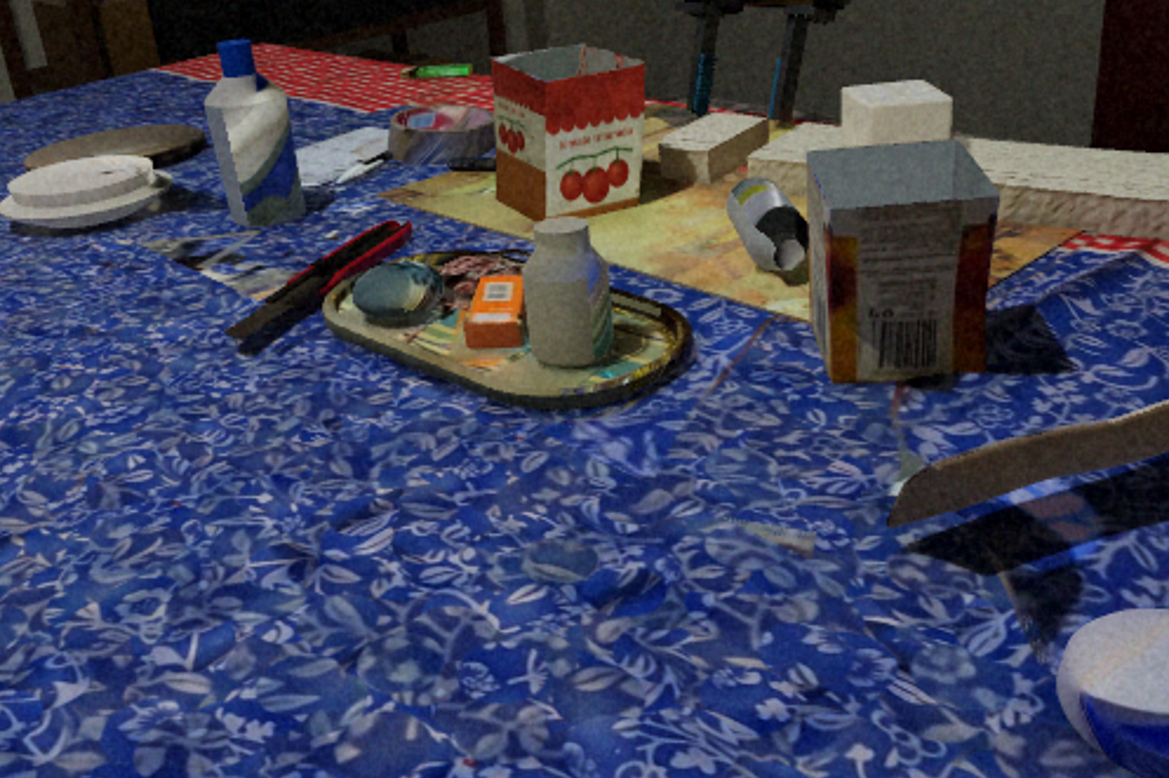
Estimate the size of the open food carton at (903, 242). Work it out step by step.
Real size ~ 11.6 cm
Opposite edges: (901, 143), (907, 378)
Apparent size = sqrt((907 - 901)**2 + (378 - 143)**2) = 235 px
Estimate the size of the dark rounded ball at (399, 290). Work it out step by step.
Real size ~ 5.2 cm
Opposite edges: (353, 290), (443, 290)
Apparent size = 443 - 353 = 90 px
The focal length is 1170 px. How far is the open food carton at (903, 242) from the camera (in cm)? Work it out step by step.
Distance from the camera = focal length * real size / apparent size = 1170 * 11.6 / 235 = 57.8 cm
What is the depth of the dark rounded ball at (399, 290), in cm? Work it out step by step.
Distance from the camera = focal length * real size / apparent size = 1170 * 5.2 / 90 = 67.6 cm
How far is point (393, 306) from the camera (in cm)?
66.6
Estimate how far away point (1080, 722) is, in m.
0.358
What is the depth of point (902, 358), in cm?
57.1
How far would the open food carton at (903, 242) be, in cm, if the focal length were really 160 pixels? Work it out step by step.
Distance from the camera = focal length * real size / apparent size = 160 * 11.6 / 235 = 7.9 cm
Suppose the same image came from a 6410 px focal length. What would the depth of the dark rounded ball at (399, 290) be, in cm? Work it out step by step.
Distance from the camera = focal length * real size / apparent size = 6410 * 5.2 / 90 = 370.4 cm
